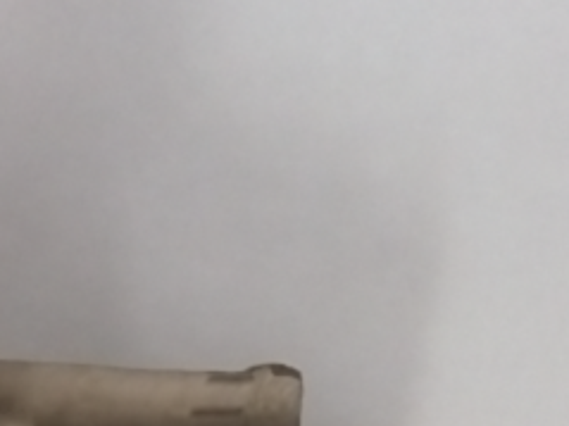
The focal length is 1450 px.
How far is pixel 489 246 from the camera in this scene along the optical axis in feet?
1.001

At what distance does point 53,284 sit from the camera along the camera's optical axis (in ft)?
0.913

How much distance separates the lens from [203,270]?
0.287 meters

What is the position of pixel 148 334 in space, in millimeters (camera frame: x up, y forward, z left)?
(-24, 285, 26)

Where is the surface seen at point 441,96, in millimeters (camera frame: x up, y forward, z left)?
(24, 298, -32)

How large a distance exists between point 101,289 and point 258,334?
0.108ft

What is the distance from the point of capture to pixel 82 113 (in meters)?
0.277

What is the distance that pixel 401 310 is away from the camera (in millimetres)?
301

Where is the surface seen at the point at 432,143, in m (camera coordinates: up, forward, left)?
(0.014, 0.298, -0.030)

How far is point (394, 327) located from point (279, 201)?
3.7cm

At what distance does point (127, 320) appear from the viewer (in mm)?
283

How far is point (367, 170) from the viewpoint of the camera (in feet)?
0.967

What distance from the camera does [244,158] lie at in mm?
287

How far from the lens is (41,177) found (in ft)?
0.904
